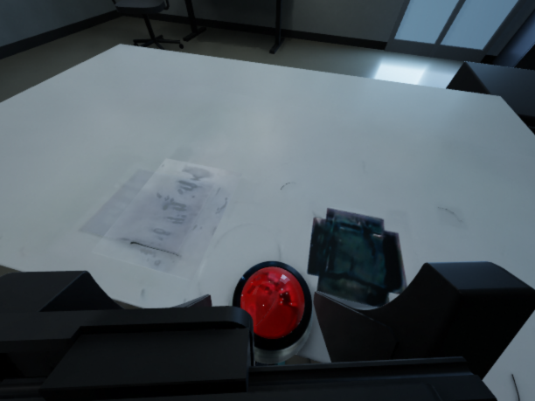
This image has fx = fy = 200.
1. how far is the spot at 194,190 in front of gripper along the direction its pointing
about 276 mm
2. Find the gripper displacement, left-right and up-down in the camera view, that aligns it with the red button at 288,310.
28 mm to the right, 87 mm down
3. Is the gripper to the left of the spot at 300,316 in the image? Return a boolean.
true
